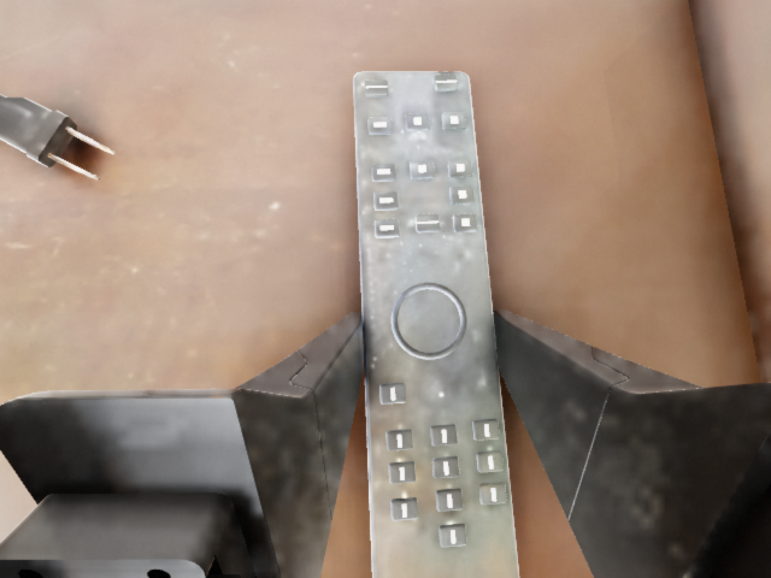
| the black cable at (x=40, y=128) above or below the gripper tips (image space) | above |
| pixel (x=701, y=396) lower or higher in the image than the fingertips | lower |
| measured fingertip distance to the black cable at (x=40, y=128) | 158 mm |
